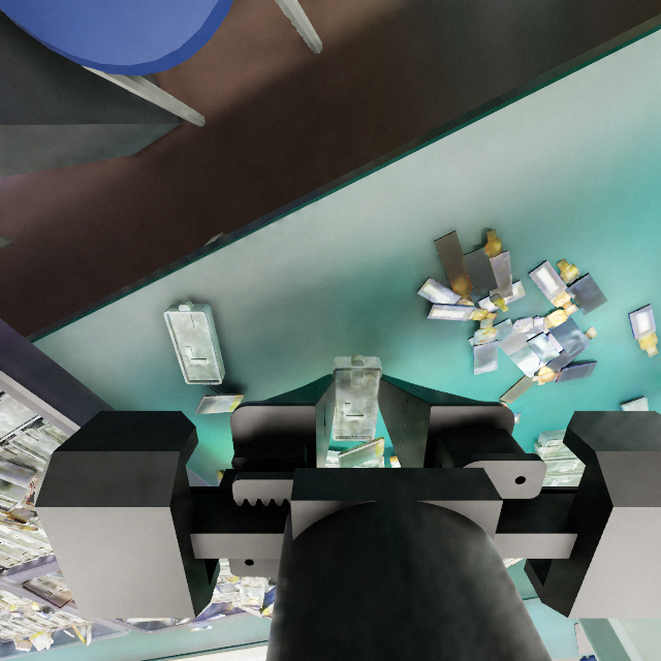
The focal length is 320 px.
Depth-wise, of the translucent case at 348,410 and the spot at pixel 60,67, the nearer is the translucent case at 348,410.
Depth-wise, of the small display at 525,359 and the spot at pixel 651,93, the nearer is the spot at pixel 651,93.
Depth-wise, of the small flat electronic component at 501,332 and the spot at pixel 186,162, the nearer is the small flat electronic component at 501,332.
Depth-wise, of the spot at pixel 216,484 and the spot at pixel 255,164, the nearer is the spot at pixel 216,484.
